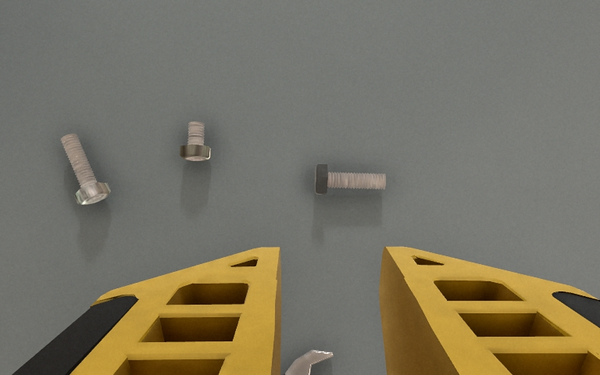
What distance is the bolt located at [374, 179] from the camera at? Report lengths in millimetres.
around 167 millimeters

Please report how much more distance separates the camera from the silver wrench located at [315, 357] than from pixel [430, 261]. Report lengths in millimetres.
around 78 millimeters

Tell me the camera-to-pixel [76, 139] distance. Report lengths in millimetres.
around 170 millimeters

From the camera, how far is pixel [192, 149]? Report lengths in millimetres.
around 165 millimeters

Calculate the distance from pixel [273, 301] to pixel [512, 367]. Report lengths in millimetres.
around 30 millimeters

